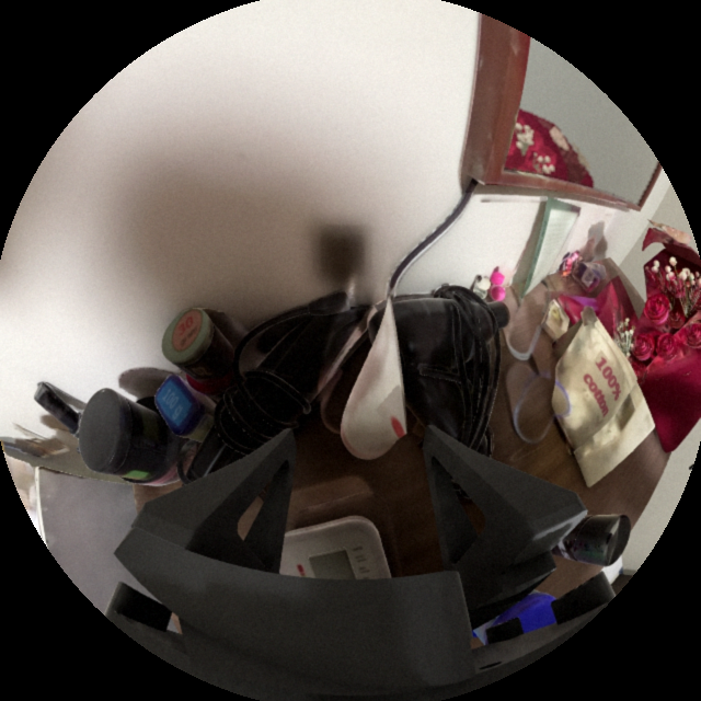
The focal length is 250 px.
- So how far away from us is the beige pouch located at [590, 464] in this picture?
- 181 millimeters.
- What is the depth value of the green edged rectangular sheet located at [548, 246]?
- 262 millimeters.
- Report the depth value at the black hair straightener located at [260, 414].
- 209 millimeters.
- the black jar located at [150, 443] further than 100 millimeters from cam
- Yes.
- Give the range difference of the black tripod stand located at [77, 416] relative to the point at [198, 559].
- 157 millimeters.
